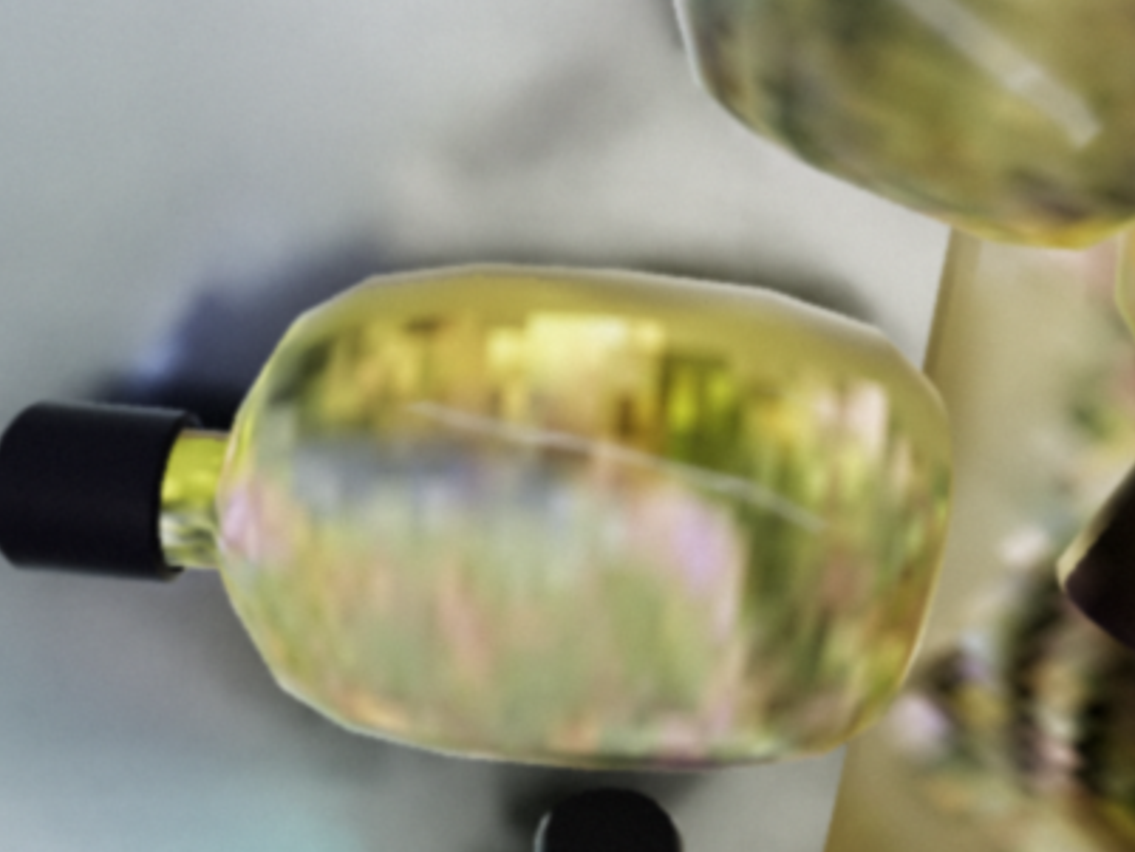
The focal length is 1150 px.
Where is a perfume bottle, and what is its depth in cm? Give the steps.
Pixel: (488, 496)
Opposite edges: (164, 475), (945, 553)
Apparent size = √((945 − 164)² + (553 − 475)²) = 785 px
Actual size ≈ 6.4 cm
Distance from the camera = focal length × actual size ÷ apparent size = 1150 × 6.4 ÷ 785 = 9.4 cm
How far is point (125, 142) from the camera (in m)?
0.10
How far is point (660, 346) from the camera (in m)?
0.09
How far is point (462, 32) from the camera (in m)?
0.10
